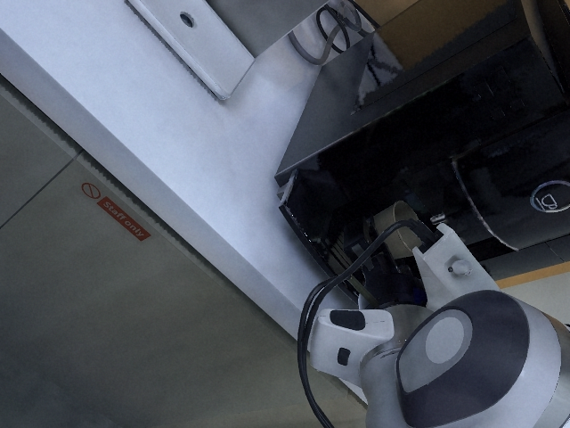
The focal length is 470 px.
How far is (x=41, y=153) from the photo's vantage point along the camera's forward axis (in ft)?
1.638

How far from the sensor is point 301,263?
58.0cm

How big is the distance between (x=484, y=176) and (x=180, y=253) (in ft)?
1.112

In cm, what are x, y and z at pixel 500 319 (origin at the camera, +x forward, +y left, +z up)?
(29.9, -13.6, -6.7)

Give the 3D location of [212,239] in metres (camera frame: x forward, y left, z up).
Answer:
(0.504, 0.078, -0.027)

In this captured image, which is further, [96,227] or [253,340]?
[253,340]

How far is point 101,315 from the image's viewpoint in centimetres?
70.3

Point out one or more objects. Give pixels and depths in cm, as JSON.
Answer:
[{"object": "drip tray", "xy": [142, 12], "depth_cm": 50.7}, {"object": "flat rectangular plate", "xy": [223, 53], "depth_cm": 57.3}]

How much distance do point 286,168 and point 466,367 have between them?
0.343 m

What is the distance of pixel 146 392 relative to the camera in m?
0.852

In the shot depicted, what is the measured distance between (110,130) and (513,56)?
36.8cm

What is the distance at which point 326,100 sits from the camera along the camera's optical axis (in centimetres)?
65.8

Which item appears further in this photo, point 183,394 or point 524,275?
point 524,275

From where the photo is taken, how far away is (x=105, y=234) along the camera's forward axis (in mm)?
565

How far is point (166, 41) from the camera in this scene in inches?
20.67

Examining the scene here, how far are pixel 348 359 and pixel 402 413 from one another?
0.097 meters

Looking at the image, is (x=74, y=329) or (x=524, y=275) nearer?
(x=74, y=329)

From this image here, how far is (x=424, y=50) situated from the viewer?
1.771ft
